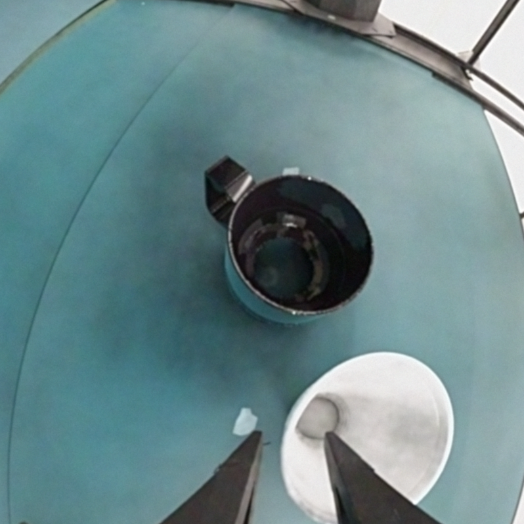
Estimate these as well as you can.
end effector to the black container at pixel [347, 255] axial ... 8.6 cm
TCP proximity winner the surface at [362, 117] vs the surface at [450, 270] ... the surface at [450, 270]
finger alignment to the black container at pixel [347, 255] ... right: 3.3 cm / up: 4.4 cm
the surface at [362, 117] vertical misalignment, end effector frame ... up: 14.2 cm
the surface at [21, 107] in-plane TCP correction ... left: 29.7 cm / up: 18.0 cm
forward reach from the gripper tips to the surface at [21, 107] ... 15.9 cm
